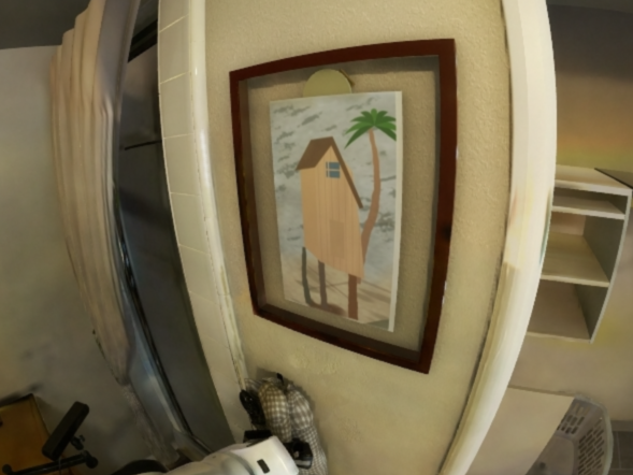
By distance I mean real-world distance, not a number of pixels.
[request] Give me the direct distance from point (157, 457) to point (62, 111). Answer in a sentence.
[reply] In the real scene, point (157, 457) and point (62, 111) are separated by 172.4cm, point to point.
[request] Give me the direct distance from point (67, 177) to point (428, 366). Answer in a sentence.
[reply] In the real scene, point (67, 177) and point (428, 366) are separated by 102.0cm, point to point.
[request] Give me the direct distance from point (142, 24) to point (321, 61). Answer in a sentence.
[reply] In the real scene, point (142, 24) and point (321, 61) are separated by 65.8cm, point to point.
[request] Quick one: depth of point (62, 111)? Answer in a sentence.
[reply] Seen from the camera, point (62, 111) lies at a depth of 65.7cm.
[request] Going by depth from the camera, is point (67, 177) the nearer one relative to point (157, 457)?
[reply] yes
